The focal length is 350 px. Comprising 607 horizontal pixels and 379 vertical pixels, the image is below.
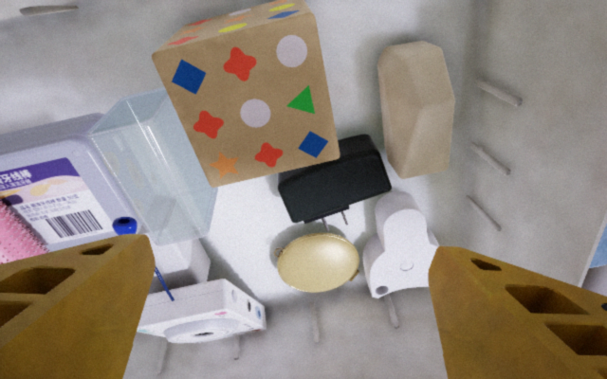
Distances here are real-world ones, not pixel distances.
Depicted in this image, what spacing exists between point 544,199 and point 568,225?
0.015 m

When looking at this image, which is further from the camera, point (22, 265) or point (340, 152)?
point (340, 152)

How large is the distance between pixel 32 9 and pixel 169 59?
55 millimetres

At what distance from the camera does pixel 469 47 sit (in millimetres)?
175

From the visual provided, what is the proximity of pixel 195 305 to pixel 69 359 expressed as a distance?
0.133 m

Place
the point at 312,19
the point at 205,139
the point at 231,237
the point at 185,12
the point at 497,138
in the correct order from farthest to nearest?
the point at 231,237
the point at 497,138
the point at 185,12
the point at 205,139
the point at 312,19

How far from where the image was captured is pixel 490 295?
71mm

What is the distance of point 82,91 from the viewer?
172 mm

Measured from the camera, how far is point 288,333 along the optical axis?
263 millimetres

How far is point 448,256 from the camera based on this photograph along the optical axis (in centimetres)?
8.9

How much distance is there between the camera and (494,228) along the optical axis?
7.98 inches

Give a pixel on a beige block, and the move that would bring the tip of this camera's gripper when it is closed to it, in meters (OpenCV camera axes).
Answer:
[414, 88], offset (0.050, -0.060, 0.048)

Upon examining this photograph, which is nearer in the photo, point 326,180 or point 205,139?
point 205,139

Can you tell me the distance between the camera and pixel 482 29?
0.168 metres

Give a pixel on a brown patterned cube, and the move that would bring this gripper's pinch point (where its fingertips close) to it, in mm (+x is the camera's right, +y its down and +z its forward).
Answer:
[265, 92], offset (-10, -52, 26)

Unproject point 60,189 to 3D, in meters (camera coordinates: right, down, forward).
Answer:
(-0.115, 0.000, 0.164)

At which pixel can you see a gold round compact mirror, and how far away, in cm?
(306, 263), 22.9 cm

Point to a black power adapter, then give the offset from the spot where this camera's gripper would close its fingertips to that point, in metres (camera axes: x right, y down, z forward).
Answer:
[335, 185], offset (0.021, -0.020, 0.091)

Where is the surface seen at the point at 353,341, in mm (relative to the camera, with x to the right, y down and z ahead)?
(36, 109, 248)

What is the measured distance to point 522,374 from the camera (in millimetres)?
61

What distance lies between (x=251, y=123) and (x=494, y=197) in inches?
5.87
